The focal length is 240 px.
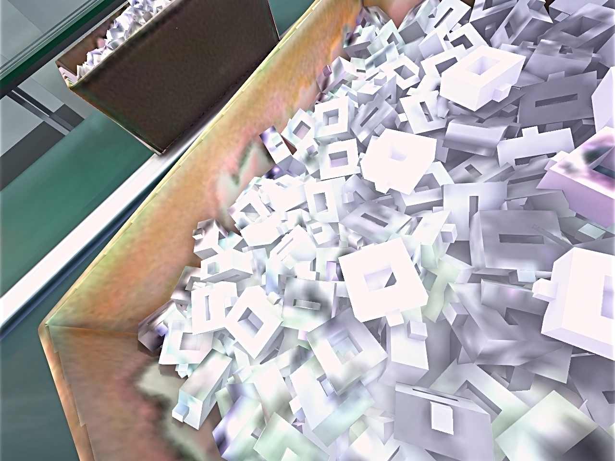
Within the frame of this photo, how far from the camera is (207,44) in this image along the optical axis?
0.770 feet

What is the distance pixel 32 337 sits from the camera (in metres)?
0.198

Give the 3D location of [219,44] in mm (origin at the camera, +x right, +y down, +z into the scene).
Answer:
(-88, -187, 243)

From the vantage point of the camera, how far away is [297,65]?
0.369 ft

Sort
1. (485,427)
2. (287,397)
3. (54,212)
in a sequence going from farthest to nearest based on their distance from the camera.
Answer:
(54,212) > (287,397) > (485,427)

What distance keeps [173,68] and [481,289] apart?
28.8 cm

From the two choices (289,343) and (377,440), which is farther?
(289,343)

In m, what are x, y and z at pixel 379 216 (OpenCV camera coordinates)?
(0.021, -0.004, 0.071)

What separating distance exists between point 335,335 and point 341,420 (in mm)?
17

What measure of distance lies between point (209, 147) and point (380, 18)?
0.114 metres

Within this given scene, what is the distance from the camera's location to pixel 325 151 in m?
0.095

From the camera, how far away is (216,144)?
0.097 meters

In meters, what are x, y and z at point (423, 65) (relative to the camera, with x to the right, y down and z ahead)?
(0.045, -0.064, 0.093)

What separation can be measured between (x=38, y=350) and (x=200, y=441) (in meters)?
0.217

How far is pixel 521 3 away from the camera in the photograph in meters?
0.087

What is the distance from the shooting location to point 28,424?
0.517ft

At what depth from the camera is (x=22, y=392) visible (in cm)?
17.3

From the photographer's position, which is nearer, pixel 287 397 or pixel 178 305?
pixel 287 397

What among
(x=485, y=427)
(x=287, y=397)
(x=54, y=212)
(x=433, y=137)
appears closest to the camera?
(x=485, y=427)

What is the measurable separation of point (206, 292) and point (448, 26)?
0.497ft

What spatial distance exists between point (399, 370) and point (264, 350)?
0.040 m

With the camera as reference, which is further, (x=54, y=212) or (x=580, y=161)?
(x=54, y=212)

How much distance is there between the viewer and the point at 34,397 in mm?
167
